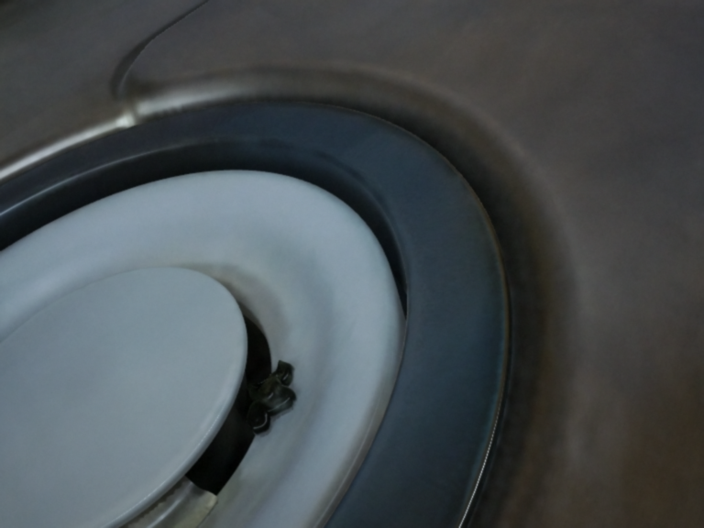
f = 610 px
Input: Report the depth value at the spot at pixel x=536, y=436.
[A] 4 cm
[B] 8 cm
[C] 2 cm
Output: B
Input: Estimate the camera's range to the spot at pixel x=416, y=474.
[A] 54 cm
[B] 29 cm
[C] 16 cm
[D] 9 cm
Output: D
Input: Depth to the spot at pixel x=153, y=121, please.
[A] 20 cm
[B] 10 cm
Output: A
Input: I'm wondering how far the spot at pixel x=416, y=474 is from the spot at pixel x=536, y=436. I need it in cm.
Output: 2 cm
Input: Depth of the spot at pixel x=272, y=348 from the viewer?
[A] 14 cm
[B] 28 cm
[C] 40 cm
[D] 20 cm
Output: A
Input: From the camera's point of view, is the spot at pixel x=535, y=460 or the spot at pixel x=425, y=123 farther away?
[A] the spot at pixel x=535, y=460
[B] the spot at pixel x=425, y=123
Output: B
